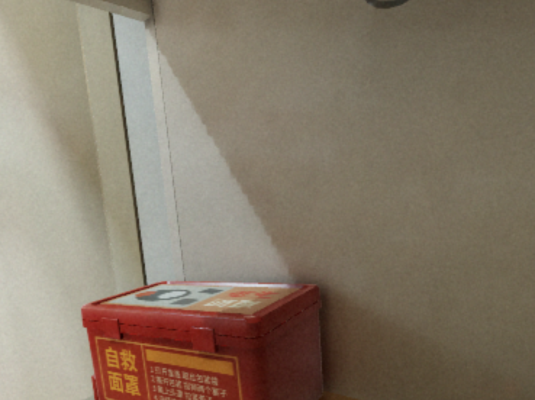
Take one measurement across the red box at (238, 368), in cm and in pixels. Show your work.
Physical size ≈ 21.1 cm
Endpoints: (92, 368), (321, 368)
Apparent size = 321 − 92 = 229 px
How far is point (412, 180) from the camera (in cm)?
31.7
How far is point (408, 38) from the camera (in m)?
0.303
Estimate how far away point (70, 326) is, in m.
0.865
